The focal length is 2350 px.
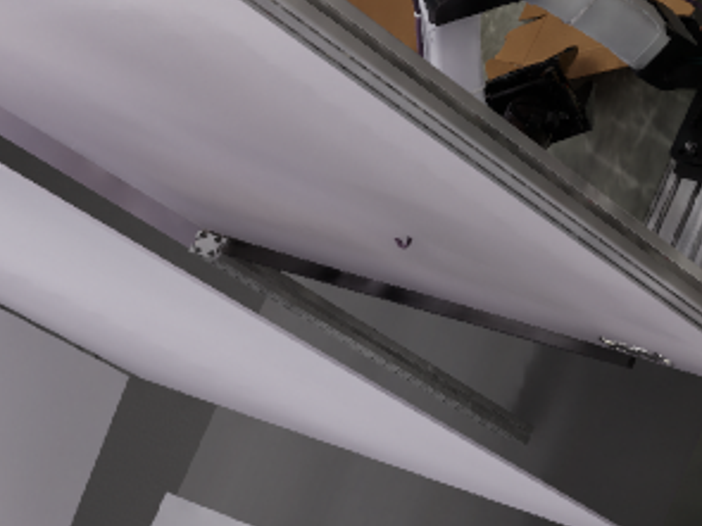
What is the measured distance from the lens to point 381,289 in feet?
9.388

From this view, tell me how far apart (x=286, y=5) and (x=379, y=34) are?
0.092 meters

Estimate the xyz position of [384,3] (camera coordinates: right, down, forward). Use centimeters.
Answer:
(4.1, -32.0, 289.5)

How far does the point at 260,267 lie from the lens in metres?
3.117

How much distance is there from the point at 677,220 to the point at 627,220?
59.5 cm

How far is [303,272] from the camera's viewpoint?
2.961m

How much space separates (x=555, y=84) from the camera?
255.8cm

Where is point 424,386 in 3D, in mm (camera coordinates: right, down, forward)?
(107, 179, 3407)

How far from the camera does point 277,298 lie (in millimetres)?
3181

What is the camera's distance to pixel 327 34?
66.87 inches

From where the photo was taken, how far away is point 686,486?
3336 mm

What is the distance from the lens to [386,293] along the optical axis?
2853mm

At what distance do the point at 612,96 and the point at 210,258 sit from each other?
2.151 feet

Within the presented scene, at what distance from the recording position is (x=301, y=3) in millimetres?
1673

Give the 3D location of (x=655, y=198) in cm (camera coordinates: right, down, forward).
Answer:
(33.5, -7.1, 258.3)
